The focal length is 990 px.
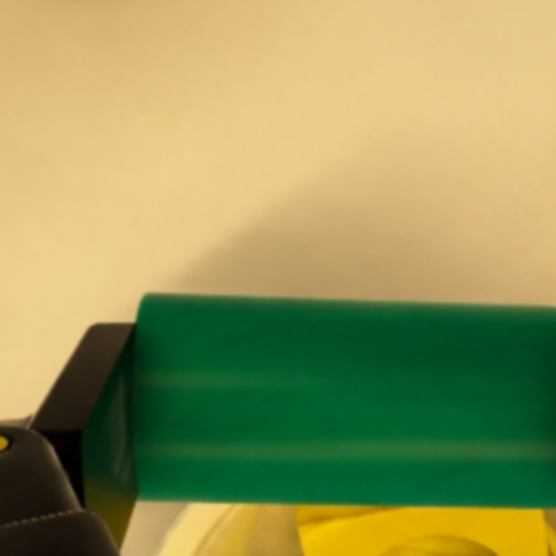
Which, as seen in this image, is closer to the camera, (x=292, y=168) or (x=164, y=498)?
(x=164, y=498)

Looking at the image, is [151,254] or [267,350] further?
[151,254]

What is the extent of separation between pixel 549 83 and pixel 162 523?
162 mm

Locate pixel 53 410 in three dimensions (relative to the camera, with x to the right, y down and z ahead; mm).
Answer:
(-23, 14, 102)

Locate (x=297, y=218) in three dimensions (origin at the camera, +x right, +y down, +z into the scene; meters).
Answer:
(0.005, -0.016, 0.260)

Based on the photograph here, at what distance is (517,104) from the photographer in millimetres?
251

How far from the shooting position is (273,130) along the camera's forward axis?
253 mm

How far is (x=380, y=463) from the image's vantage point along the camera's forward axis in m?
0.129

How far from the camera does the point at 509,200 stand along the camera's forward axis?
0.258m

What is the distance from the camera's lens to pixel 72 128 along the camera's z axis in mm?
253

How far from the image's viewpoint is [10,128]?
25.3cm

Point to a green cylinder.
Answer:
(196, 416)

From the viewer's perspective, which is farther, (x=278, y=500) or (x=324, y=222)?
(x=324, y=222)

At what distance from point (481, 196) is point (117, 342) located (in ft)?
0.516

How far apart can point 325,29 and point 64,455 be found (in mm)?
172

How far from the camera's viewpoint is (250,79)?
250 mm

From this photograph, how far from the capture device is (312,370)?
0.128 metres

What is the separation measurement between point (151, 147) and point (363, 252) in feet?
0.203
